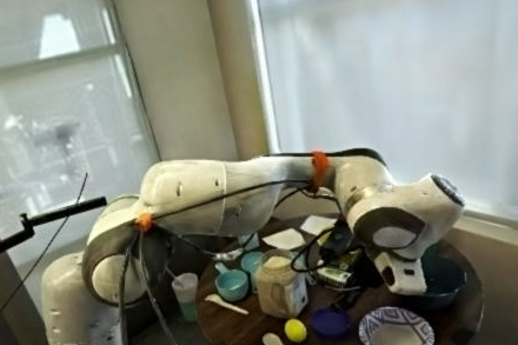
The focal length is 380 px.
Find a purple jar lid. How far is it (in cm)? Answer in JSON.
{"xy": [332, 323], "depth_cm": 91.8}
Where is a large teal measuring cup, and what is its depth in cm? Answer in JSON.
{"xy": [234, 279], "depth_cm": 111.5}
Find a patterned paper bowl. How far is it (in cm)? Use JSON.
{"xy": [393, 323], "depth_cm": 87.4}
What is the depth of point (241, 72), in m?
2.241
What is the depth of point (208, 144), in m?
2.493
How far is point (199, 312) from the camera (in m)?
1.051
